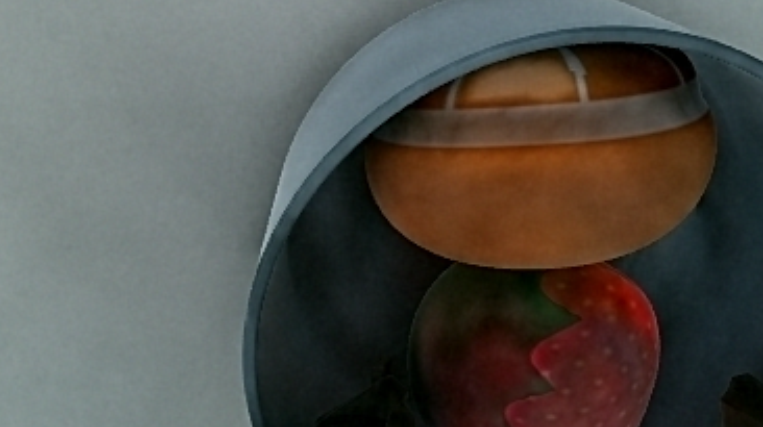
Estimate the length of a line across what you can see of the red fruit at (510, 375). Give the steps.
Physical span ≈ 4.8 cm
Endpoints: (408, 374), (656, 378)
Span in pixels = sqrt((656 - 408)^2 + (378 - 374)^2) = 248 px
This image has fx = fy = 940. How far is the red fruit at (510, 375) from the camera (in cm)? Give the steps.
Distance = focal length * physical span / span in pixels = 940 * 4.8 / 248 = 18.2 cm
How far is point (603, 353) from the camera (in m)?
0.170
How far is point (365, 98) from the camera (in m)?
0.143
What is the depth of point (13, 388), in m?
0.210
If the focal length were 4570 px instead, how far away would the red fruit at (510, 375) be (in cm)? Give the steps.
Distance = focal length * physical span / span in pixels = 4570 * 4.8 / 248 = 88.5 cm
